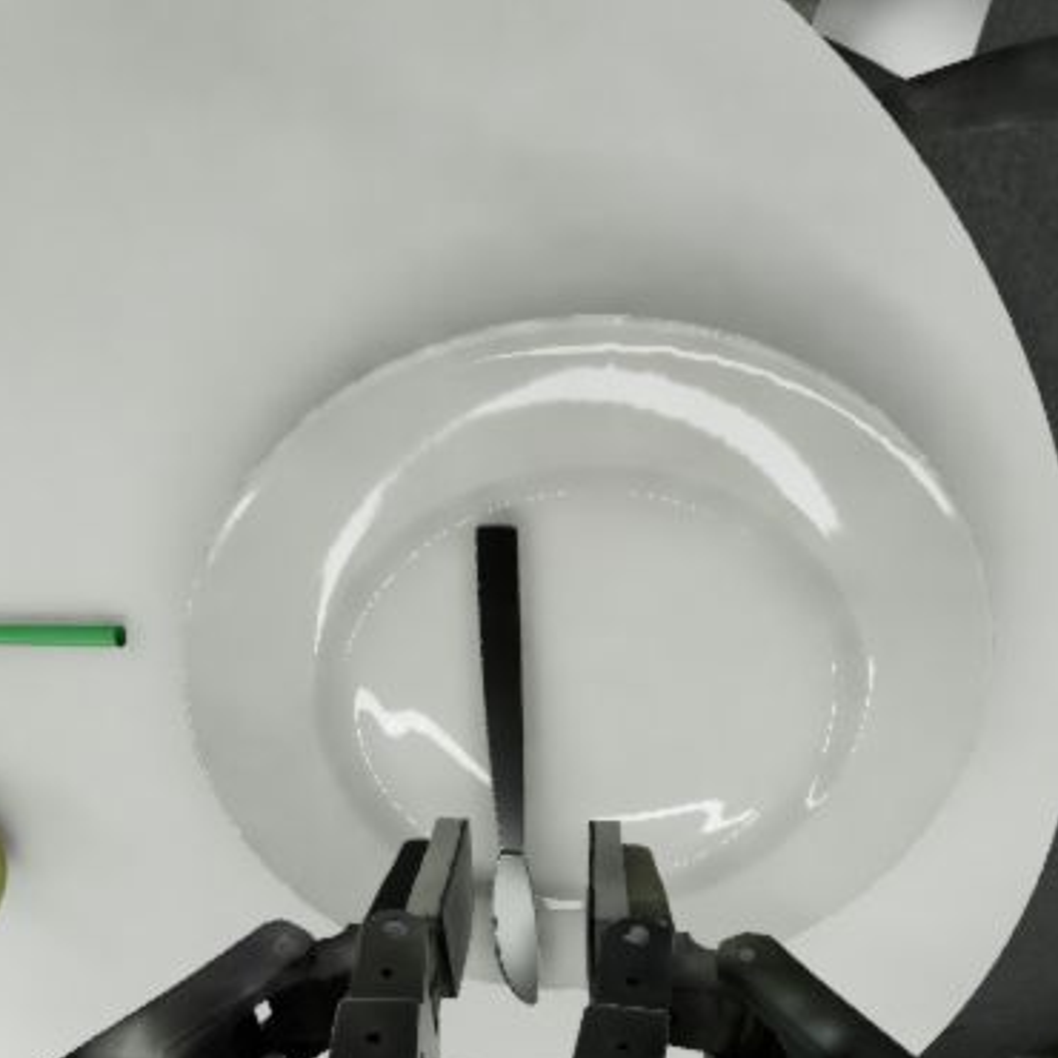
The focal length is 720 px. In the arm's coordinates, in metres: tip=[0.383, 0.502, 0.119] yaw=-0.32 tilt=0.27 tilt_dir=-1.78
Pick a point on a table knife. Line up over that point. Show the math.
Table knife: pixel (498, 653)
Where the gripper would land: (536, 687)
Error right in the image ≈ -0.010 m
Error up in the image ≈ 0.017 m
Image right, in the arm's axes = (cos(yaw), sin(yaw)) = (cos(-0.32), sin(-0.32)) = (0.949, -0.315)
Image up, in the arm's axes = (-sin(yaw), cos(yaw)) = (0.315, 0.949)
Move = error right × image right + error up × image up = -0.010 × (0.949, -0.315) + 0.017 × (0.315, 0.949) = (-0.004, 0.019) m
New position = tip + move = (0.383, 0.502) + (-0.004, 0.019) = (0.379, 0.521) m
Distance to move = √((-0.004)² + 0.019²) = 0.019 m
Lined up before the move (within 0.02 m)? 0.019 < 0.02, so yes
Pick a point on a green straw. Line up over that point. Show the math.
Green straw: pixel (118, 633)
Where the gripper would land: (536, 687)
Error right in the image ≈ -0.148 m
Error up in the image ≈ 0.015 m
Image right, in the arm's axes = (cos(yaw), sin(yaw)) = (cos(-0.32), sin(-0.32)) = (0.949, -0.315)
Image up, in the arm's axes = (-sin(yaw), cos(yaw)) = (0.315, 0.949)
Move = error right × image right + error up × image up = -0.148 × (0.949, -0.315) + 0.015 × (0.315, 0.949) = (-0.136, 0.061) m
New position = tip + move = (0.383, 0.502) + (-0.136, 0.061) = (0.247, 0.563) m
Distance to move = √((-0.136)² + 0.061²) = 0.149 m
Lined up before the move (within 0.02 m)? 0.149 ≥ 0.02, so no
